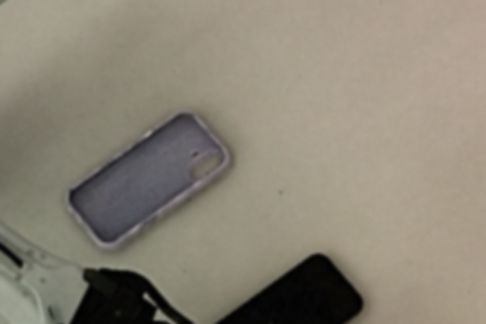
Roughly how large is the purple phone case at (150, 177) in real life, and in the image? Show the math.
True size ≈ 15.3 cm
Edges: (82, 226), (212, 133)
Size in pixels = √((212 - 82)² + (226 - 133)²) = 160 px
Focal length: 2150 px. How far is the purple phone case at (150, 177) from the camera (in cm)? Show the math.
Depth = focal length × true size / size in pixels = 2150 × 15.3 / 160 = 205.6 cm
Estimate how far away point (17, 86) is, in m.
2.11
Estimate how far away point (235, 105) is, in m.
2.06
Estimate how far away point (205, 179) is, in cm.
202.0
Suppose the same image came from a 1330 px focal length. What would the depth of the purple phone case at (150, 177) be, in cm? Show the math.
Depth = focal length × true size / size in pixels = 1330 × 15.3 / 160 = 127.2 cm
